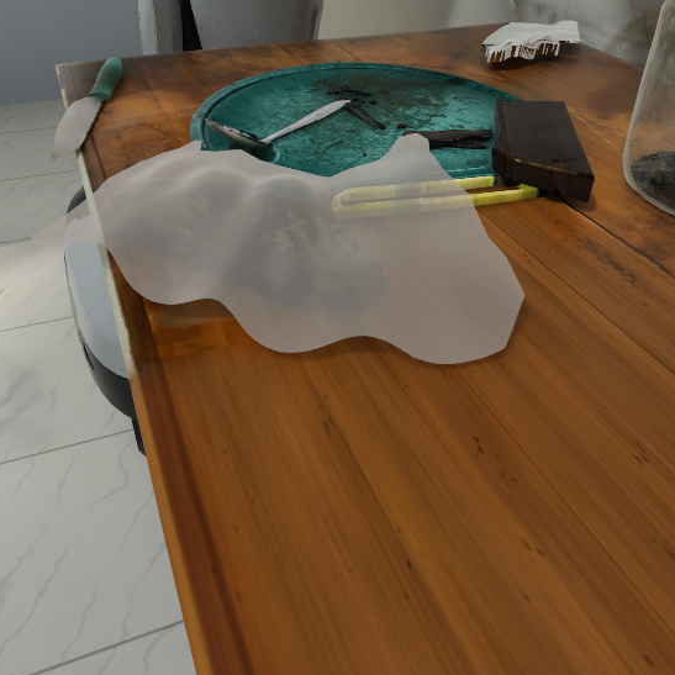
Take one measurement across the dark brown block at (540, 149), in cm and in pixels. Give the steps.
Real span ~ 6.3 cm
Edges: (493, 146), (584, 152)
Span in the image = sqrt((584 - 493)**2 + (152 - 146)**2) = 91 px
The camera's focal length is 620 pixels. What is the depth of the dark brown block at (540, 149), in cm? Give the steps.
Distance = focal length * real span / span in the image = 620 * 6.3 / 91 = 42.9 cm
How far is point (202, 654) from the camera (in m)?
0.202
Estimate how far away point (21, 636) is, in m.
0.946
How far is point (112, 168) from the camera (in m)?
0.472
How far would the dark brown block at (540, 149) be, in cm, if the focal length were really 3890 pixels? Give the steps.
Distance = focal length * real span / span in the image = 3890 * 6.3 / 91 = 269.3 cm
